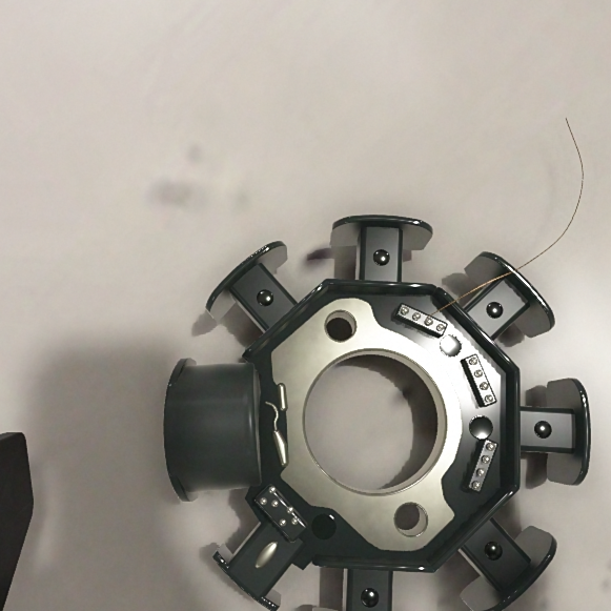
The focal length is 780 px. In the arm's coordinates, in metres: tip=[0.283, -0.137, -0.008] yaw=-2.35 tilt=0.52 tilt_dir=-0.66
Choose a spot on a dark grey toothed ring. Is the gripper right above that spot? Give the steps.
Dark grey toothed ring: pixel (346, 530)
Where the gripper would land: (347, 457)
Gap right in the image ≈ 0.000 m
Gap up in the image ≈ -0.014 m
Image right, in the arm's axes = (cos(yaw), sin(yaw)) = (cos(-2.35), sin(-2.35)) = (-0.703, -0.711)
Image up, in the arm's axes = (-sin(yaw), cos(yaw)) = (0.711, -0.703)
Move = gap right * image right + gap up * image up = 0.000 * (-0.703, -0.711) + (-0.014) * (0.711, -0.703) = (-0.010, 0.010) m
Goal = tip + move = (0.283, -0.137) + (-0.010, 0.010) = (0.273, -0.127) m
Length of the move = sqrt((-0.010)^2 + 0.010^2) = 0.014 m
Lined up (within 0.02 m)? 0.014 < 0.02, so yes
